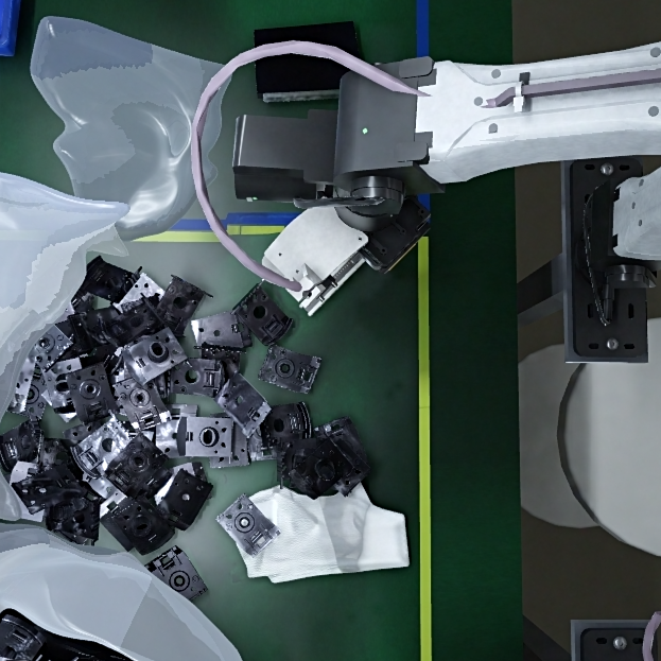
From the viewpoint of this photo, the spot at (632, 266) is seventy-four centimetres away.
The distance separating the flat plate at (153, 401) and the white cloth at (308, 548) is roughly twenty centimetres.
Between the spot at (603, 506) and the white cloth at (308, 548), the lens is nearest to the white cloth at (308, 548).
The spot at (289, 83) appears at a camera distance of eighty-seven centimetres.
